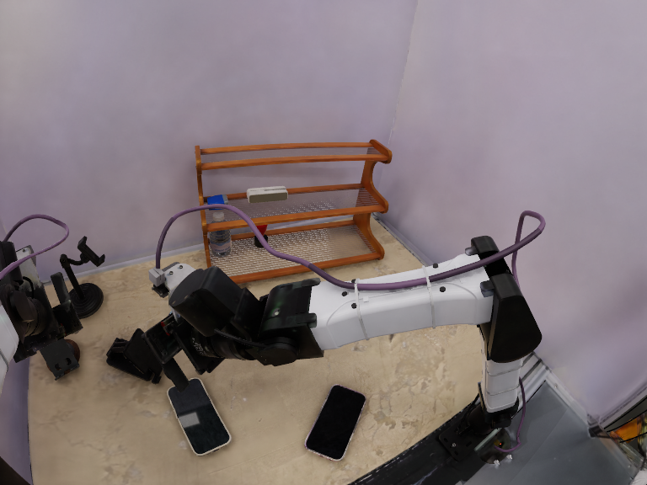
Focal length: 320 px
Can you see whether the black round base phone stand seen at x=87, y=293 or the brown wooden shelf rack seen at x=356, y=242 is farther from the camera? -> brown wooden shelf rack
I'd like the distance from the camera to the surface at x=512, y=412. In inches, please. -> 16.9
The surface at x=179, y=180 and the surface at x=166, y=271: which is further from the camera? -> surface at x=179, y=180
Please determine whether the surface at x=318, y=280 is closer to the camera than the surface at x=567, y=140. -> yes
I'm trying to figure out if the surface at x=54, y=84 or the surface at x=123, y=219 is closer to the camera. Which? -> surface at x=54, y=84
